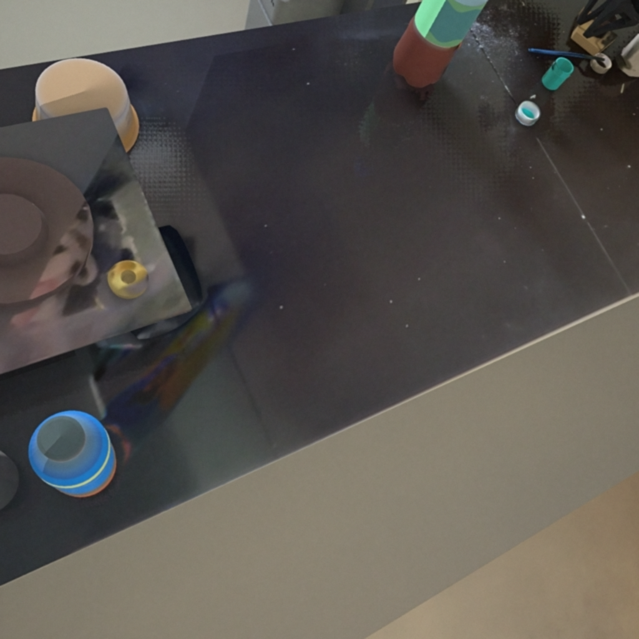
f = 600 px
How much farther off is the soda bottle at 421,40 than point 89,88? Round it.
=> Around 14 cm deeper.
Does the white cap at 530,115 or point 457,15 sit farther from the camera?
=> The white cap at 530,115, I'd say.
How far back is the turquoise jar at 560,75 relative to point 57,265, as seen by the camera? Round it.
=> The turquoise jar at 560,75 sits 38 cm further back.
